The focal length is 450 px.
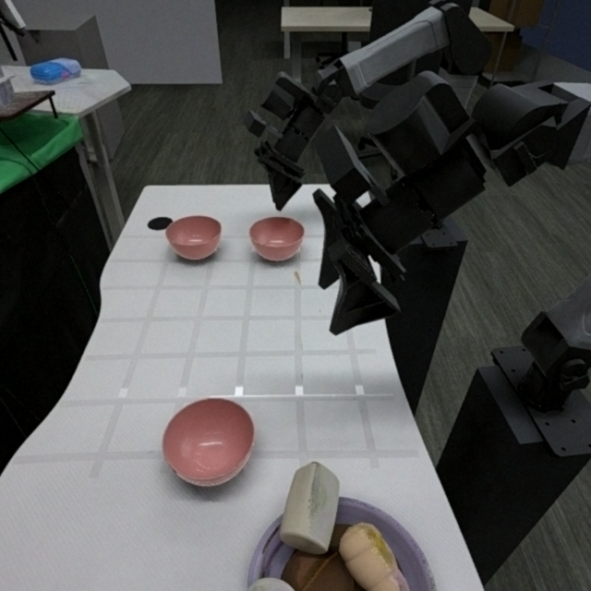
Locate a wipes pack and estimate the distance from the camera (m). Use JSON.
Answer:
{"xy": [42, 72], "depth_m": 1.719}

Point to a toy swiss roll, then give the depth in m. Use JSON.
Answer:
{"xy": [312, 499], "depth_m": 0.472}

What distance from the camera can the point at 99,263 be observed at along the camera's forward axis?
153.0cm

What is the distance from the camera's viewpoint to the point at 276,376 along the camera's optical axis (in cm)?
71.4

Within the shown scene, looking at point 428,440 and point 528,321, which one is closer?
point 428,440

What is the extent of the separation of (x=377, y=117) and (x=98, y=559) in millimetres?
557

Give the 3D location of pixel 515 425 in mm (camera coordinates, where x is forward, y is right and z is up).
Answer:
(650, 321, -189)

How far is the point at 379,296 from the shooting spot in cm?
42.4

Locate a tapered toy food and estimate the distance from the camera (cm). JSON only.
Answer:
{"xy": [357, 549], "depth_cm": 45.6}

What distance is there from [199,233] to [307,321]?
1.154 feet

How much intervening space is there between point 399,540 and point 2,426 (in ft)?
3.113

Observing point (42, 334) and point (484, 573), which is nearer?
point (484, 573)

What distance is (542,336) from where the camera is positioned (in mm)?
602

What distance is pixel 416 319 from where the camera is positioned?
1167 mm

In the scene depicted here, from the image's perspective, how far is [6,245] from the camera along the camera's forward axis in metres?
1.040

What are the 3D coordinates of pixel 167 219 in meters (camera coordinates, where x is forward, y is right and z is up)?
(1.073, -0.308, 0.183)

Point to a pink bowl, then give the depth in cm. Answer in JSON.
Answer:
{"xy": [271, 240], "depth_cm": 98.6}

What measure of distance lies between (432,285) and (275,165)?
495mm

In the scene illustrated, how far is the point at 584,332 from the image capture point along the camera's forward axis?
55.0 cm

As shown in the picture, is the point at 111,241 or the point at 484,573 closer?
the point at 484,573

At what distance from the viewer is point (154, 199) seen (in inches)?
45.40
